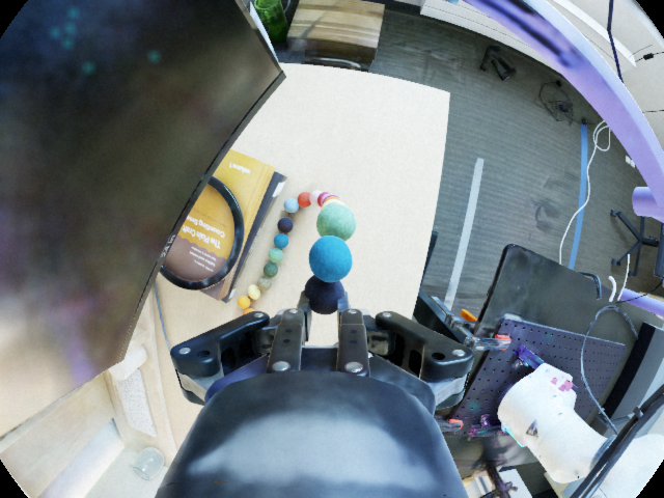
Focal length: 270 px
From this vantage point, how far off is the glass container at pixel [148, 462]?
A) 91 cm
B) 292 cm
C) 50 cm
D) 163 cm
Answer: C
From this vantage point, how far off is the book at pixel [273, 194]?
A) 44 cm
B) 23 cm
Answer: A
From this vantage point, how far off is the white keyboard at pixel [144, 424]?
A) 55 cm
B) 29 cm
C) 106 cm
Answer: A
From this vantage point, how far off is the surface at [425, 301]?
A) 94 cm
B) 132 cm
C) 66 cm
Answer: A
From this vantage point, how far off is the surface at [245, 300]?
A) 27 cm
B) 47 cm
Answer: B
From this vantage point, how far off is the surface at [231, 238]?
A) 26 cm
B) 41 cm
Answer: B
